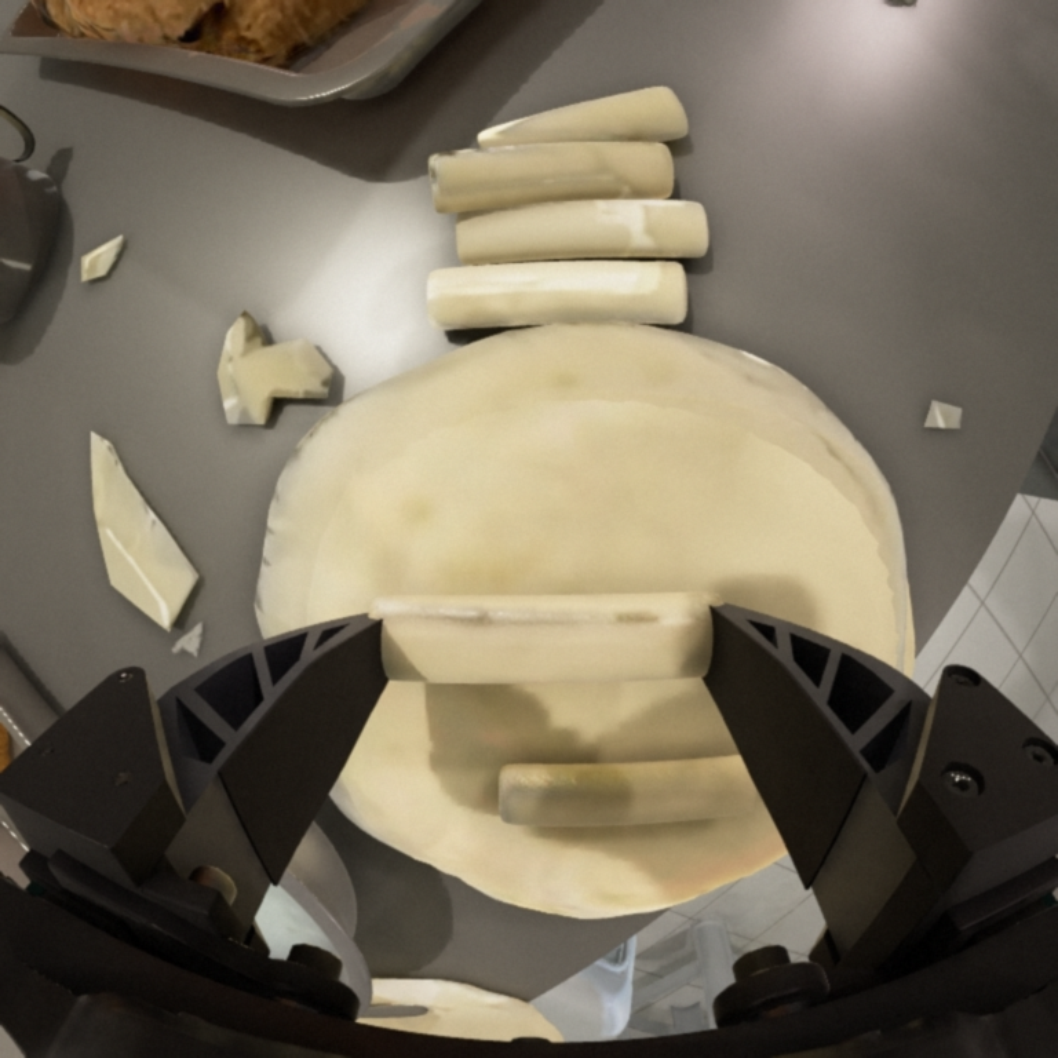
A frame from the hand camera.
The pale roll at column 431, row 656: how wide?
Answer:
Close to 0.019 metres.
Check the length of the pale roll at column 431, row 656.
Answer:
I make the pale roll at column 431, row 656 about 0.071 metres.
Taking depth into account, what's the distance between the steel tray at column 411, row 29 and the pale scrap at column 128, row 548?
Answer:
Estimated: 0.226 metres.
Is the pale scrap at column 128, row 548 farther from the camera than the steel tray at column 411, row 29, or is it the other way around?
Answer:
The pale scrap.
